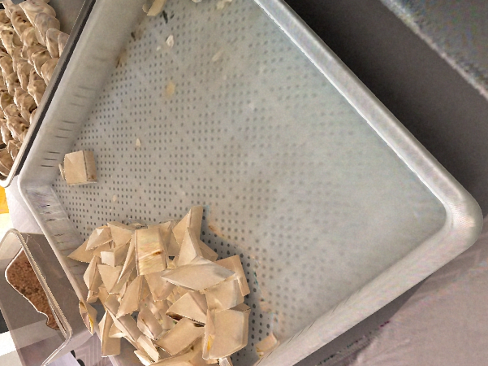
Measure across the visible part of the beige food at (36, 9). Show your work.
Actual size: about 3.6 cm
Opposite edges: (26, 15), (47, 4)
Size in pixels = sqrt((47 - 26)^2 + (15 - 4)^2) = 24 px
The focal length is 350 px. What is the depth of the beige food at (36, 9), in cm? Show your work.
Depth = focal length * actual size / size in pixels = 350 * 3.6 / 24 = 52.5 cm
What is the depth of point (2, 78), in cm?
61.8
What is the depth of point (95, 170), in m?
0.527
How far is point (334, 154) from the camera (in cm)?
33.2
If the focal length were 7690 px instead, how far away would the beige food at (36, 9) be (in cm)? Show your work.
Depth = focal length * actual size / size in pixels = 7690 * 3.6 / 24 = 1153.5 cm
